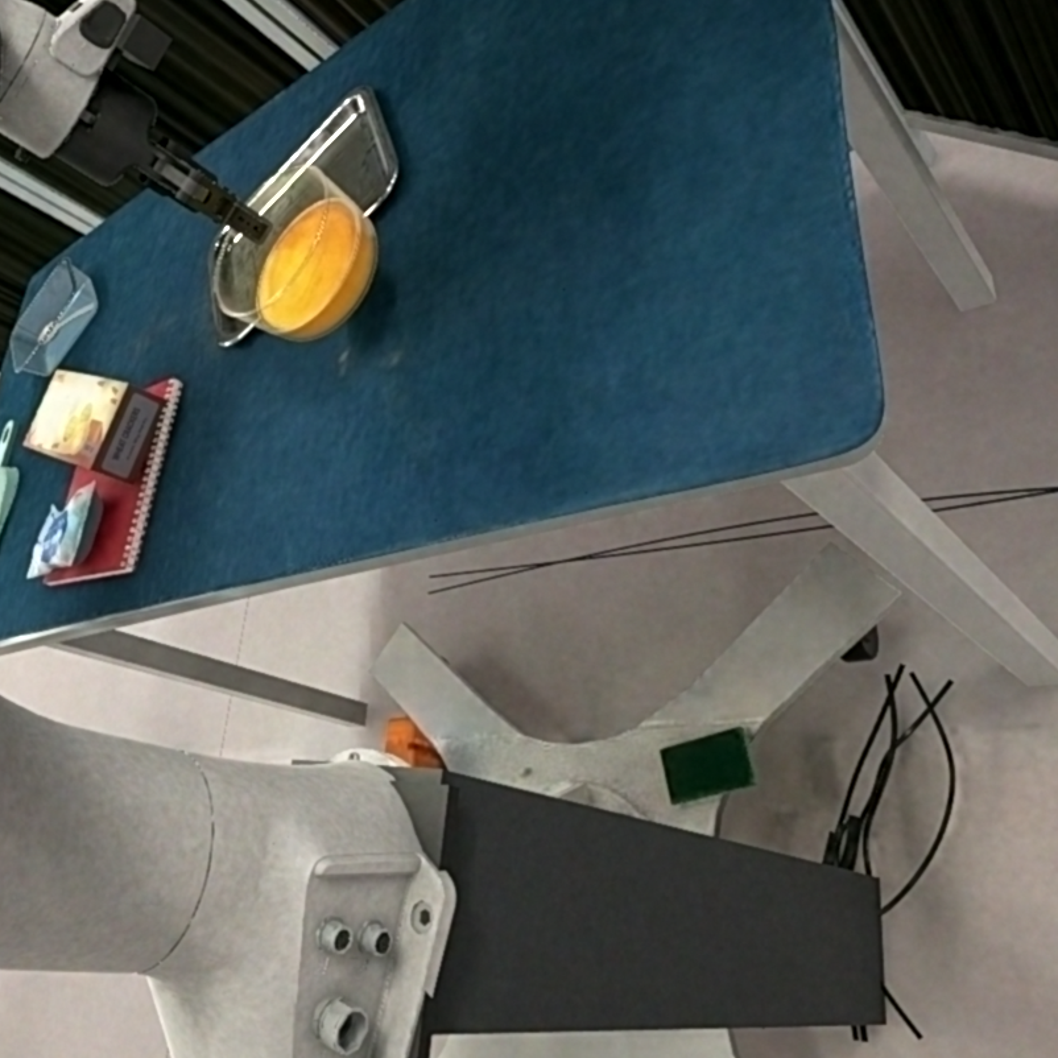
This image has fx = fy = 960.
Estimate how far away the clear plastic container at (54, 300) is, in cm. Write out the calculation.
True size ≈ 15.7 cm
Opposite edges: (18, 373), (85, 275)
Apparent size = √((85 − 18)² + (373 − 275)²) = 119 px
Depth = focal length × true size ÷ apparent size = 960 × 15.7 ÷ 119 = 126.7 cm
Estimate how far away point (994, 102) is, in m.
1.082
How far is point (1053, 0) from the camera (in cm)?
87.7
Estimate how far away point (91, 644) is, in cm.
131.5
